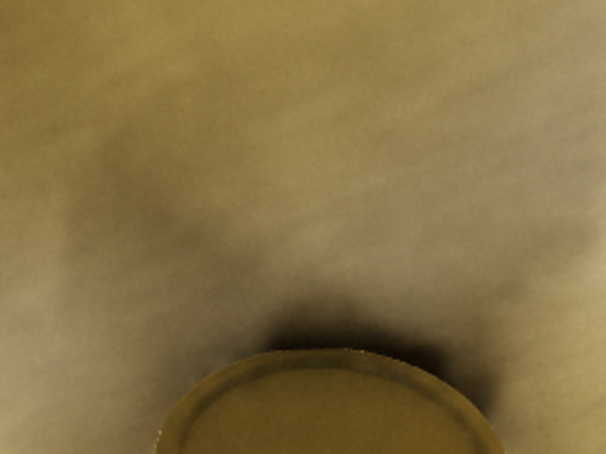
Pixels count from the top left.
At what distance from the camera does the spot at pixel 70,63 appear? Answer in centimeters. about 11.7 cm
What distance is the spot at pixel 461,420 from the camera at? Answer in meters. about 0.132 m
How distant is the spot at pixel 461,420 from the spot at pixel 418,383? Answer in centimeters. about 0.7 cm
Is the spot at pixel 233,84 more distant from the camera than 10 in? no
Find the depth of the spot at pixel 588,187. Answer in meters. about 0.128 m
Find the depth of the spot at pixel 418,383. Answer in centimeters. about 13.7 cm
